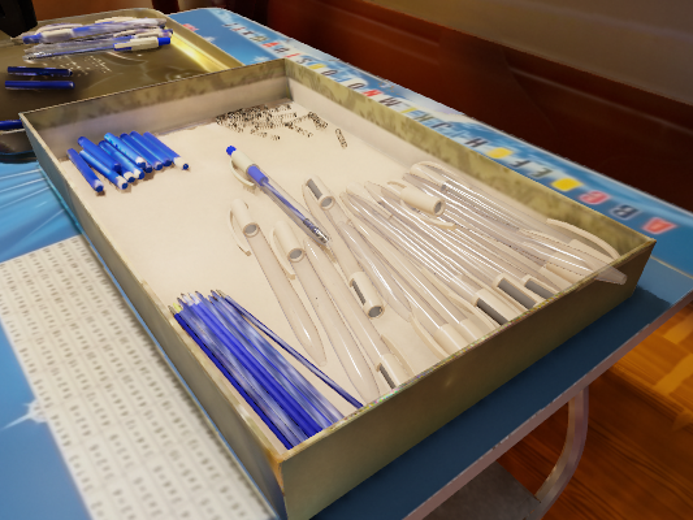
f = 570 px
[request] Is the small blue cylinder seen at (87, 174) or pixel (493, 94) the nearer one?
[reply] The small blue cylinder seen at (87, 174) is in front.
[request] Is the blue ink refill seen at (284, 371) or pixel (397, 38) the nearer one?
[reply] The blue ink refill seen at (284, 371) is in front.
[request] Is the beige pen component seen at (393, 373) or pixel (537, 33) the nearer one?
[reply] The beige pen component seen at (393, 373) is in front.
[request] Is pixel (229, 78) or pixel (457, 81) the nearer one?
[reply] Pixel (229, 78) is in front.
[request] Is pixel (315, 467) or pixel (298, 168) the nearer one?
[reply] Pixel (315, 467) is in front.
[request] Please give distance of the blue ink refill seen at (284, 371) from the small blue cylinder seen at (87, 174). Measure in centimeters.
[reply] 20.6 centimeters or so.
